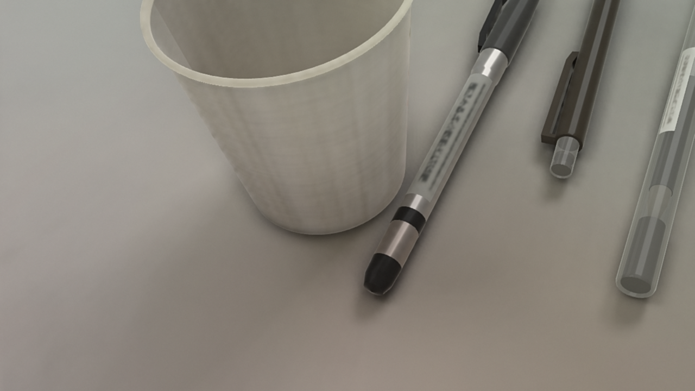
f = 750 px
Depth comparison of the spot at pixel (379, 186) and the dark brown click pen at (605, 24): the farther is the dark brown click pen at (605, 24).
Measured from the camera, the silver marker at (496, 55) is 25 cm away.
The photo places the translucent pen at (643, 270) at a depth of 19 cm.
